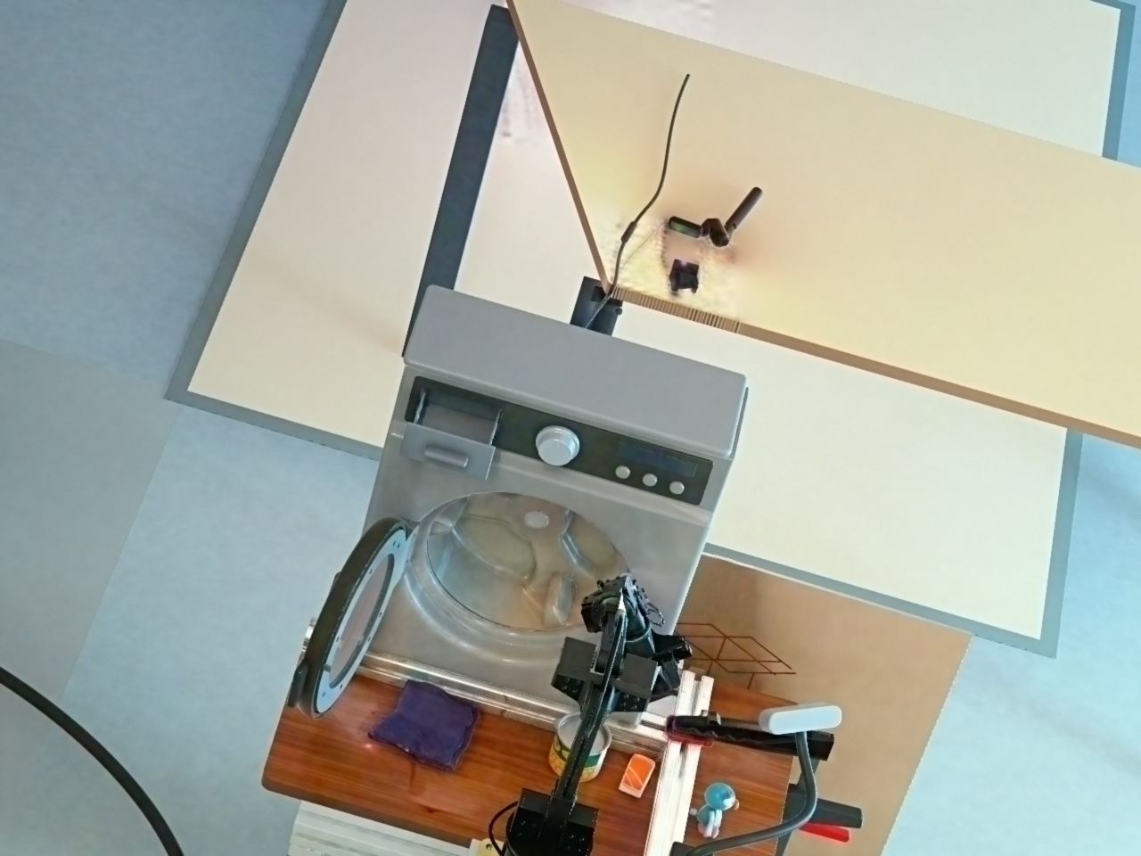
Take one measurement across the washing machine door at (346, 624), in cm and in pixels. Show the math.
True size ~ 24.6 cm
Edge pixels: (304, 715), (396, 517)
Size in pixels = sqrt((396 - 304)**2 + (715 - 517)**2) = 218 px
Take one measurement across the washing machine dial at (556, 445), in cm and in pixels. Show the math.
True size ~ 5.0 cm
Edge pixels: (535, 445), (579, 445)
Size in pixels = 579 - 535 = 44 px
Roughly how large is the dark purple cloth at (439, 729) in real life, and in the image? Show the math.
True size ~ 9.8 cm
Edge pixels: (394, 708), (468, 744)
Size in pixels = sqrt((468 - 394)**2 + (744 - 708)**2) = 82 px
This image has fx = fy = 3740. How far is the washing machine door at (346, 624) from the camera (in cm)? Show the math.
Depth = focal length * true size / size in pixels = 3740 * 24.6 / 218 = 422.0 cm
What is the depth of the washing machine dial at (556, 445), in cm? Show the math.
Depth = focal length * true size / size in pixels = 3740 * 5.0 / 44 = 425.0 cm
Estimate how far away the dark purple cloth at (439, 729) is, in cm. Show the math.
Depth = focal length * true size / size in pixels = 3740 * 9.8 / 82 = 447.0 cm
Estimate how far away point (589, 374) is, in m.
4.25
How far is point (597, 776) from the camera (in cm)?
447.1
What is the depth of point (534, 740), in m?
4.49
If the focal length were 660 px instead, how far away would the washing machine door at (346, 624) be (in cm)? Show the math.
Depth = focal length * true size / size in pixels = 660 * 24.6 / 218 = 74.5 cm
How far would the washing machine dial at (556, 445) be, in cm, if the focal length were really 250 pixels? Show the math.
Depth = focal length * true size / size in pixels = 250 * 5.0 / 44 = 28.4 cm
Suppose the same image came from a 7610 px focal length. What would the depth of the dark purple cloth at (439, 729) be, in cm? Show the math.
Depth = focal length * true size / size in pixels = 7610 * 9.8 / 82 = 909.5 cm
